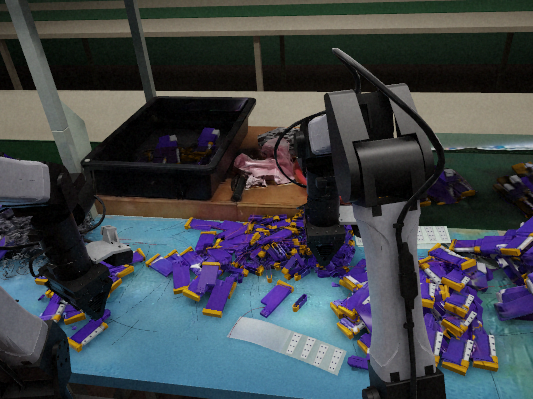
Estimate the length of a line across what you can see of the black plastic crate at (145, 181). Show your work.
Physical span ≈ 34.6 cm
Opposite edges: (98, 146), (238, 148)
Apparent span = √((238 - 98)² + (148 - 146)²) = 140 px
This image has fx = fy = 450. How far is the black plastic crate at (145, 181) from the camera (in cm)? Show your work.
Distance from the camera = focal length × physical span / apparent span = 450 × 34.6 / 140 = 111.2 cm
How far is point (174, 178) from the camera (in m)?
1.00
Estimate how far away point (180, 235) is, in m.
1.01
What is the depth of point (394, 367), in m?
0.48
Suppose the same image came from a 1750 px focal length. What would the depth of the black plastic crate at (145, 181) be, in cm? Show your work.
Distance from the camera = focal length × physical span / apparent span = 1750 × 34.6 / 140 = 432.5 cm
